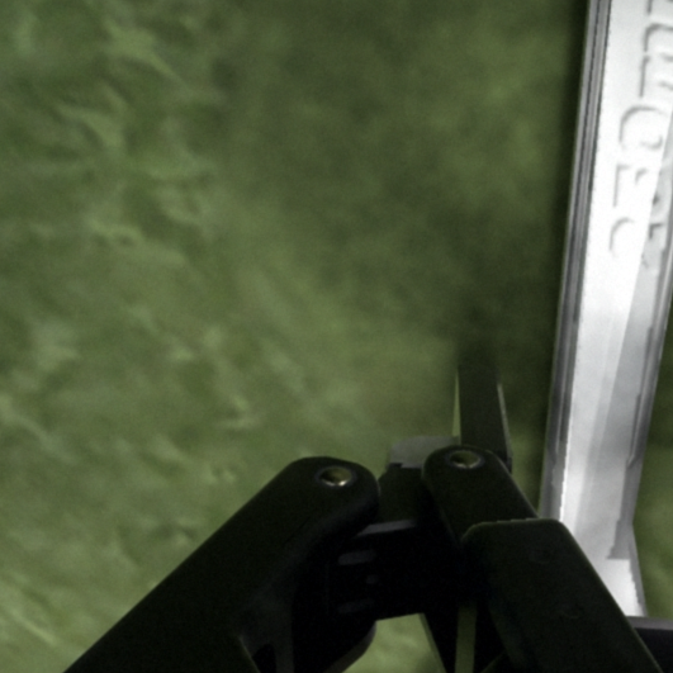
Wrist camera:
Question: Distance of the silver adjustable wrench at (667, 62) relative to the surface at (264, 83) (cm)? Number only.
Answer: 7.3

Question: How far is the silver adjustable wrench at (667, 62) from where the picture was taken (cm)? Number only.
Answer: 14.3

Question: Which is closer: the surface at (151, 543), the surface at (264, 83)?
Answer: surface at (264, 83)

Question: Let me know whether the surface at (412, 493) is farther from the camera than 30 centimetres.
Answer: no

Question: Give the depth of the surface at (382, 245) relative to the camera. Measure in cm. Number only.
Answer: 17.0

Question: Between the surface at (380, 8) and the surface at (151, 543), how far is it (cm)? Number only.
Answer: 12.8

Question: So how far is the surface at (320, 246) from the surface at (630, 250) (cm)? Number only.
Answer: 6.0

